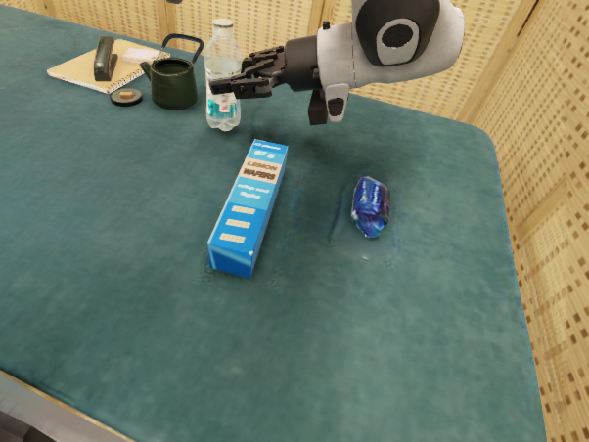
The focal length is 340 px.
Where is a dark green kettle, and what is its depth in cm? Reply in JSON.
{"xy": [176, 81], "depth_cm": 60.9}
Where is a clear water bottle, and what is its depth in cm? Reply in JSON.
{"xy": [221, 60], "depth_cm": 50.4}
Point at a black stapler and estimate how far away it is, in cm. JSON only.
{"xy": [103, 63], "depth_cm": 66.8}
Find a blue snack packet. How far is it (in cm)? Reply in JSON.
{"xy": [366, 202], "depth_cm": 47.2}
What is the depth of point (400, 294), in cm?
40.2
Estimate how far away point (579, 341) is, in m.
0.453
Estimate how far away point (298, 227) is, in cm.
46.3
